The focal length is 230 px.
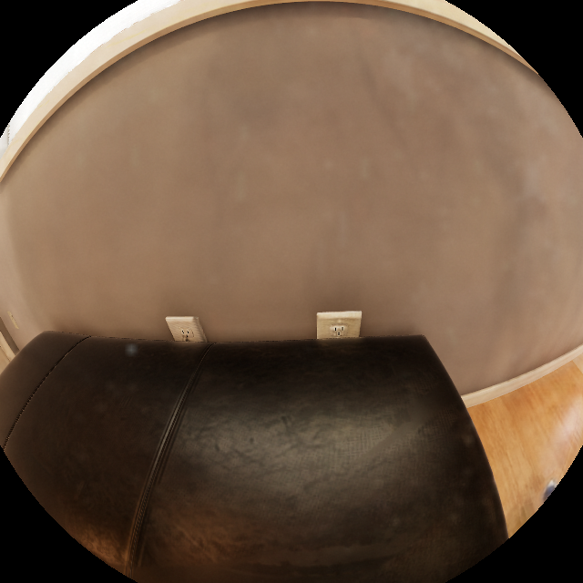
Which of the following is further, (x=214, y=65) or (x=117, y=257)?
(x=117, y=257)

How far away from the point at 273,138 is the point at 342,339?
1.090 ft

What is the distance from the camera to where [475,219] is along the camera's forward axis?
0.28 metres

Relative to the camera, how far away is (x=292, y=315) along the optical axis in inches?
15.73

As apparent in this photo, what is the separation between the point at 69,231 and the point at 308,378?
1.929 ft

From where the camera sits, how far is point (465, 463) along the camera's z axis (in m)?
0.14

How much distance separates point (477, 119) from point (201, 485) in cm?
61.8

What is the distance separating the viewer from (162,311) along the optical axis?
414 mm

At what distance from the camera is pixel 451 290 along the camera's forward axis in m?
0.36

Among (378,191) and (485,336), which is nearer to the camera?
(378,191)

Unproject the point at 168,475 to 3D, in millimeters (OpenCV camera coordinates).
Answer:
(-135, 202, 164)

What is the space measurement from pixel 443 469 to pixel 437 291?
0.30m

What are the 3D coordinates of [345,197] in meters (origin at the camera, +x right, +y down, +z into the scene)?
(0.076, -0.133, 0.295)

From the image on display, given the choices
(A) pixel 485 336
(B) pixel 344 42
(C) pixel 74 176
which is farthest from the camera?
(A) pixel 485 336

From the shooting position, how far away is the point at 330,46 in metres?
0.18

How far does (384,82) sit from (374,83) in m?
0.02

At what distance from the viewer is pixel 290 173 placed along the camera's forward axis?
0.28 m

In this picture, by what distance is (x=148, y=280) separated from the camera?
37.9 centimetres

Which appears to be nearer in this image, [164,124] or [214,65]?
[214,65]

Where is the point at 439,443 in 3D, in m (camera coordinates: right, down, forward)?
(0.165, 0.169, 0.175)

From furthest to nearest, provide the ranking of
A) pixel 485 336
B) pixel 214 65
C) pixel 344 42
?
1. pixel 485 336
2. pixel 214 65
3. pixel 344 42

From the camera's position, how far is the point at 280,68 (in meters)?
0.20

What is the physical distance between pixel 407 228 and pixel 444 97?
23.2 cm
